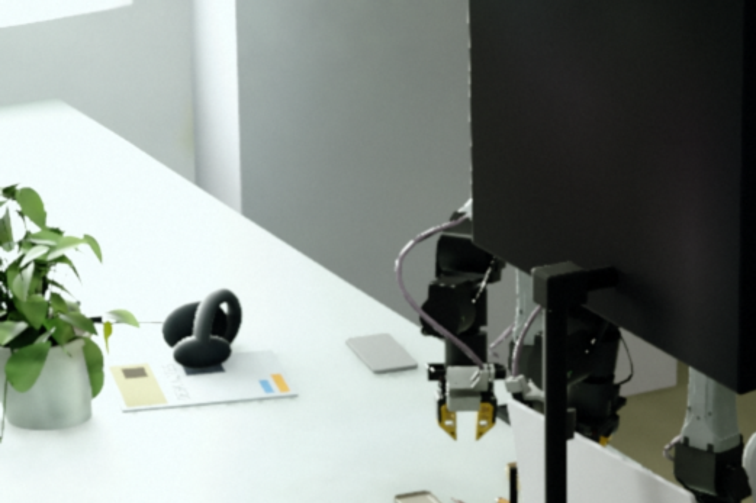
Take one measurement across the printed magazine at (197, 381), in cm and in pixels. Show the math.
Physical size ≈ 25.9 cm
Edge pixels: (111, 389), (285, 373)
Size in the image = √((285 − 111)² + (389 − 373)²) = 175 px
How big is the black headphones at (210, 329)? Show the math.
Physical size ≈ 11.7 cm
Edge pixels: (171, 347), (242, 315)
Size in the image = √((242 − 171)² + (347 − 315)²) = 78 px
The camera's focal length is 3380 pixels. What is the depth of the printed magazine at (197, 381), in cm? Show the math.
Depth = focal length × physical size ÷ size in the image = 3380 × 25.9 ÷ 175 = 500.2 cm
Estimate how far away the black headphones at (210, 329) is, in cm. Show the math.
Depth = focal length × physical size ÷ size in the image = 3380 × 11.7 ÷ 78 = 507.0 cm
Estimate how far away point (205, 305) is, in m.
5.03
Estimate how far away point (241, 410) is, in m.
4.88
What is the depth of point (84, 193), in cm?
583.9
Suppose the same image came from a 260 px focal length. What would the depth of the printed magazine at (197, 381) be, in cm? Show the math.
Depth = focal length × physical size ÷ size in the image = 260 × 25.9 ÷ 175 = 38.5 cm
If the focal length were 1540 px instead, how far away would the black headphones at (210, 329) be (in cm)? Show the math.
Depth = focal length × physical size ÷ size in the image = 1540 × 11.7 ÷ 78 = 231.0 cm
